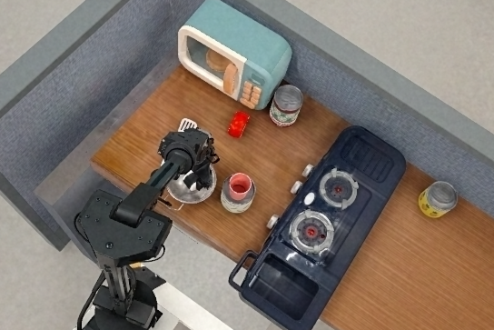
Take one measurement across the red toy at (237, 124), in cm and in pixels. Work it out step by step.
Real size ~ 5.6 cm
Edges: (233, 136), (243, 112)
Apparent size = sqrt((243 - 233)**2 + (136 - 112)**2) = 26 px
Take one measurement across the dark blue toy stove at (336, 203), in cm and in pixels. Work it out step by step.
Real size ~ 44.2 cm
Edges: (262, 315), (380, 138)
Apparent size = sqrt((380 - 262)**2 + (315 - 138)**2) = 213 px
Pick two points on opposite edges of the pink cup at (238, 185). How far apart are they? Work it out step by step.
Real size ~ 5.0 cm
Edges: (233, 197), (244, 174)
Apparent size = sqrt((244 - 233)**2 + (197 - 174)**2) = 25 px
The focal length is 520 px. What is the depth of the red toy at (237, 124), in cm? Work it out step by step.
Distance = focal length * real size / apparent size = 520 * 5.6 / 26 = 112.0 cm
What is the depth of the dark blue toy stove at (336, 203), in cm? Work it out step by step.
Distance = focal length * real size / apparent size = 520 * 44.2 / 213 = 107.9 cm
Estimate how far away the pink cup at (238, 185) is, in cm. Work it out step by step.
Distance = focal length * real size / apparent size = 520 * 5.0 / 25 = 104.0 cm
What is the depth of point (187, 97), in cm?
114.1
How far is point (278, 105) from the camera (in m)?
1.078
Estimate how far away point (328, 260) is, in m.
1.005
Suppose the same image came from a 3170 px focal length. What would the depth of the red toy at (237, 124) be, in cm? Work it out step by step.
Distance = focal length * real size / apparent size = 3170 * 5.6 / 26 = 682.8 cm
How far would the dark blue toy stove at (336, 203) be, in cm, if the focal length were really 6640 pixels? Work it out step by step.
Distance = focal length * real size / apparent size = 6640 * 44.2 / 213 = 1377.9 cm
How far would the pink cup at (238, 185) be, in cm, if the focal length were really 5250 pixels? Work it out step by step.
Distance = focal length * real size / apparent size = 5250 * 5.0 / 25 = 1050.0 cm
